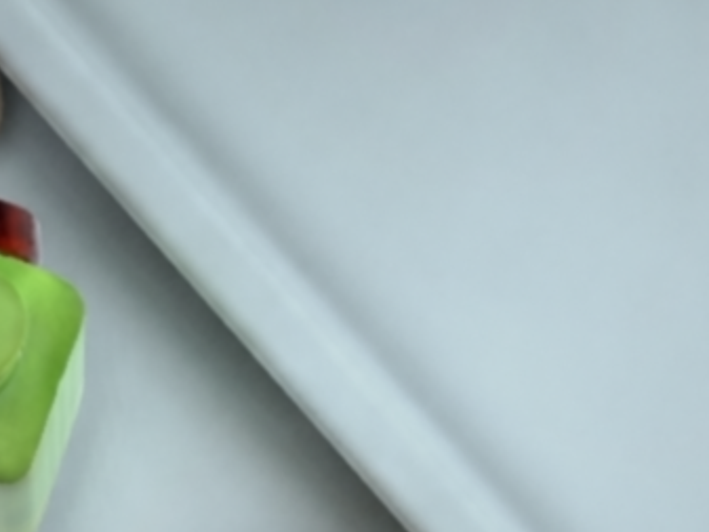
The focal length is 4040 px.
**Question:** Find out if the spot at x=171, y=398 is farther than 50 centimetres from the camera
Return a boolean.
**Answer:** true

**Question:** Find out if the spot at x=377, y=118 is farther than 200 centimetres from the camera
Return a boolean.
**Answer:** false

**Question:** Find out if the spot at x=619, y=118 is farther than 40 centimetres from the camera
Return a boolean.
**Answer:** true

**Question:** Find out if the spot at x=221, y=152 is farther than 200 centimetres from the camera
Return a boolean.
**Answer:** false

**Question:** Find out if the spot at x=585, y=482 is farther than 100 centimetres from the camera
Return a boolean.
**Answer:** false

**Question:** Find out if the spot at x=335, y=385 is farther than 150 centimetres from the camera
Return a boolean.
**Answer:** false

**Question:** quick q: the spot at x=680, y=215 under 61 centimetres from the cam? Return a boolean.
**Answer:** false

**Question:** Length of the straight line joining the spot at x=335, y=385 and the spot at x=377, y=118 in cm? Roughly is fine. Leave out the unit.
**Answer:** 7

